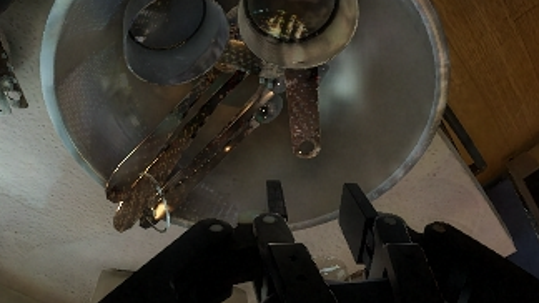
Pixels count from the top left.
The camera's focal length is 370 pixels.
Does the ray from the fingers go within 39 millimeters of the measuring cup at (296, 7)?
Nope
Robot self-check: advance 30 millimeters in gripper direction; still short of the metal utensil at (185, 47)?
Yep
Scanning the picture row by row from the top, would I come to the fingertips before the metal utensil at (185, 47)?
Nope
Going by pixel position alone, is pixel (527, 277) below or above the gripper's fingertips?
Below
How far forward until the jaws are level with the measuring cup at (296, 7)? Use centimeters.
4.1 centimeters
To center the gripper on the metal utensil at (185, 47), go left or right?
Left
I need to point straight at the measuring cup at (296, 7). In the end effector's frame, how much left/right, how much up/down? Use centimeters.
Left: 0.4 centimeters and up: 9.1 centimeters
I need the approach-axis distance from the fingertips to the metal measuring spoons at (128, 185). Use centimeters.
3.3 centimeters
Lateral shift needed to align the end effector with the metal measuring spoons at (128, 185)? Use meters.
Left: 0.099 meters
